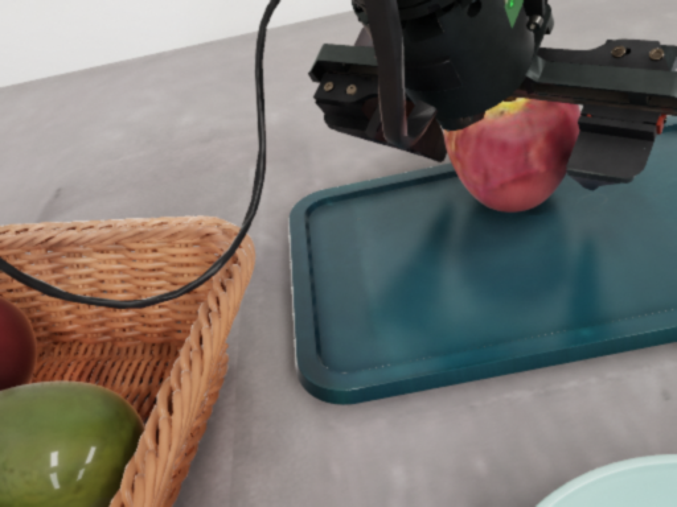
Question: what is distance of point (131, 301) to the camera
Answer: Estimated at 23.4 centimeters.

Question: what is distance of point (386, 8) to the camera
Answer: Estimated at 17.9 centimeters.

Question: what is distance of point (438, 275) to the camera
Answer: Estimated at 31.7 centimeters.

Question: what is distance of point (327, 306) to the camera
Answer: Estimated at 31.4 centimeters.

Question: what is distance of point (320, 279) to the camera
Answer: Estimated at 33.1 centimeters.

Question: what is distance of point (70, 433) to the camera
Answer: Estimated at 20.8 centimeters.

